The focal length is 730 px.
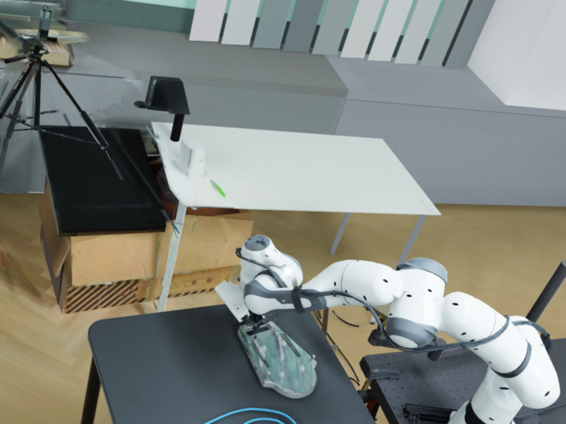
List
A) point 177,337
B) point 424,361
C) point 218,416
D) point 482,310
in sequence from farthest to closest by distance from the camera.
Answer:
point 424,361, point 177,337, point 218,416, point 482,310

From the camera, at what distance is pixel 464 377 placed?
223.4cm

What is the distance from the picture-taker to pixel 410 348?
5.603ft

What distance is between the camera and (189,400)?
1.92m

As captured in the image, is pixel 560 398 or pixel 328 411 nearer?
pixel 328 411

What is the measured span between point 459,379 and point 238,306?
29.11 inches

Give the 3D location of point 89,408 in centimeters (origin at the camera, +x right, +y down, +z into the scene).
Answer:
(-57.6, 58.5, 217.7)

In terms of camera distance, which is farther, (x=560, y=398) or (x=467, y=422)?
(x=560, y=398)

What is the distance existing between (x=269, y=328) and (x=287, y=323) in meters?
0.07

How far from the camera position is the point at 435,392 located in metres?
2.15

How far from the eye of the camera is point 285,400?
2006 mm

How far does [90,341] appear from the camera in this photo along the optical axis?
1995 mm

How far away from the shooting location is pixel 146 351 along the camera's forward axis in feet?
6.62

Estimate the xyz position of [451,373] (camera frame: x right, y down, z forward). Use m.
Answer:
(0.515, 0.493, 2.234)

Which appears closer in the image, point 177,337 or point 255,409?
point 255,409

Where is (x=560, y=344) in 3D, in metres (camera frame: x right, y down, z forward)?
(0.948, 0.453, 2.503)

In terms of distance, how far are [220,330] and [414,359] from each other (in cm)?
60.2

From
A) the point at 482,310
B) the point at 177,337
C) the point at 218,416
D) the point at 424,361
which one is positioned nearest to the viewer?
the point at 482,310

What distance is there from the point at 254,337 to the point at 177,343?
219 mm

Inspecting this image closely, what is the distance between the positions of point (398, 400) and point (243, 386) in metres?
0.45

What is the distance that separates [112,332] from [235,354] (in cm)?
35.1

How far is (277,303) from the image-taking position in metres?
1.83

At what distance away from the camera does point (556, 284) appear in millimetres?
2180
